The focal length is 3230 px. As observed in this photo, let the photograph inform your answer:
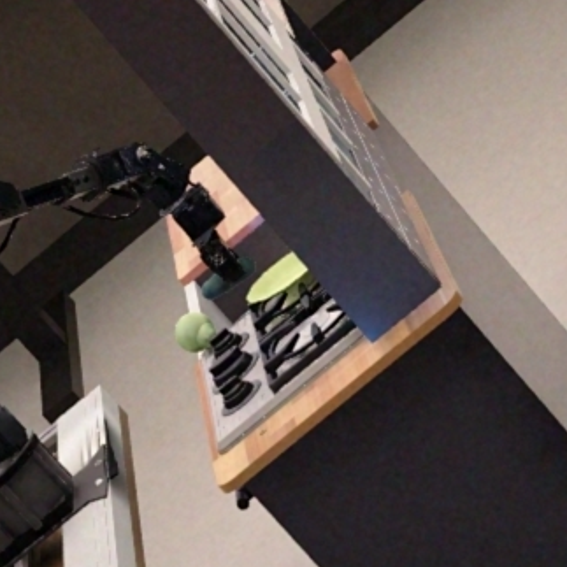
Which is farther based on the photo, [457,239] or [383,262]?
[457,239]

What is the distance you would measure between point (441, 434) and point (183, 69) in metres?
0.43

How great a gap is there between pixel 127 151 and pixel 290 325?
1.454 feet

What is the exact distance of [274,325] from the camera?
10.665ft

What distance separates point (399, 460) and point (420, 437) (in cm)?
3.0

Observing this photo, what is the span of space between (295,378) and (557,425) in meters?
0.25

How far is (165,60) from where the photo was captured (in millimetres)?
2942

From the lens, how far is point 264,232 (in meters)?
3.68

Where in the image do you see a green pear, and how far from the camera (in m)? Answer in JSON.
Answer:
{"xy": [193, 327], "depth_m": 3.326}

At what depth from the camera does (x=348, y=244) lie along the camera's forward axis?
3005 millimetres

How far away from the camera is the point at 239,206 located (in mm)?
3758

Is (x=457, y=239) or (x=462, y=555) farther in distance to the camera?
(x=457, y=239)

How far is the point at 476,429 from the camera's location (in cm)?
306.6

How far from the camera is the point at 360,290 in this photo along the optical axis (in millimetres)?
3018

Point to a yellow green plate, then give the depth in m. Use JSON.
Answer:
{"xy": [267, 281], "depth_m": 3.289}

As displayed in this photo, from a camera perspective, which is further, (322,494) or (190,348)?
(190,348)

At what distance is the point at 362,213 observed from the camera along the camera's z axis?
9.834ft

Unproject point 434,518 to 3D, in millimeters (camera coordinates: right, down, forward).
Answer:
(145, 225, 3088)

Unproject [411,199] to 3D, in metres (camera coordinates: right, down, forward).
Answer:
(0.131, -0.086, 3.311)

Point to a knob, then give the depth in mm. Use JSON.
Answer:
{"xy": [237, 367], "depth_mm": 3189}
